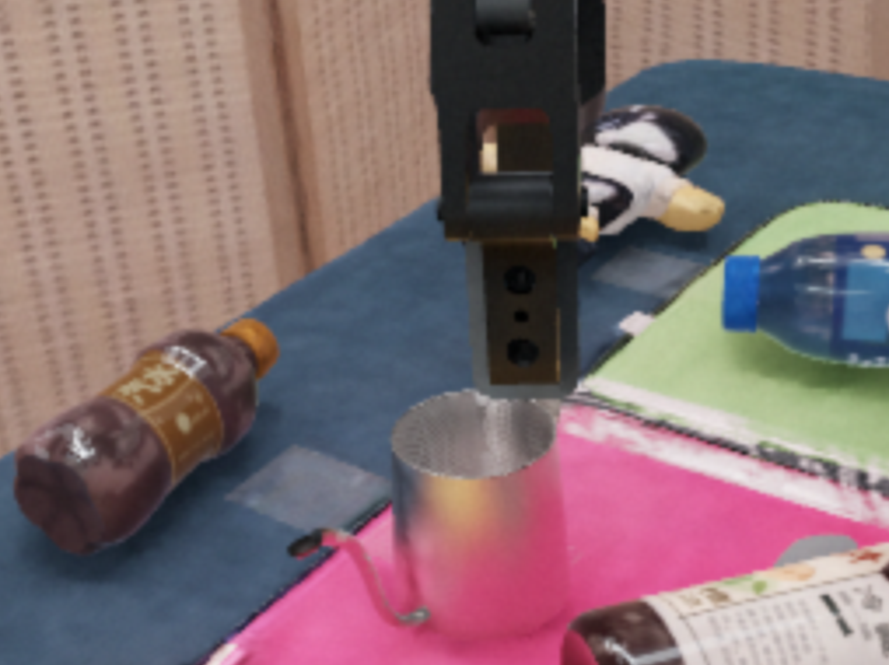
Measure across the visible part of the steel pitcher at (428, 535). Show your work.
Physical size ~ 9.2 cm
Edge pixels: (428, 399), (428, 630)
Apparent size = 630 - 399 = 231 px
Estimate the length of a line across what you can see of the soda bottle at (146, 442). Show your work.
Physical size ~ 5.2 cm
Edge pixels: (102, 390), (178, 479)
Apparent size = sqrt((178 - 102)**2 + (479 - 390)**2) = 117 px
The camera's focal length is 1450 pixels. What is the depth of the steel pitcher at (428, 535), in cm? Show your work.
Depth = focal length * physical size / apparent size = 1450 * 9.2 / 231 = 57.7 cm
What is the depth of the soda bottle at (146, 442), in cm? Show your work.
Depth = focal length * physical size / apparent size = 1450 * 5.2 / 117 = 64.4 cm
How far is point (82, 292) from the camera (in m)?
1.269
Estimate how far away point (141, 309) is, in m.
1.322
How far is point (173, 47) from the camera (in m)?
1.268
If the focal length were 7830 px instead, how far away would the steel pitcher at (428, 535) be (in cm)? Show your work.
Depth = focal length * physical size / apparent size = 7830 * 9.2 / 231 = 311.8 cm
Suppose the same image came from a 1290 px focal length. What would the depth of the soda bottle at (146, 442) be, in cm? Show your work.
Depth = focal length * physical size / apparent size = 1290 * 5.2 / 117 = 57.3 cm
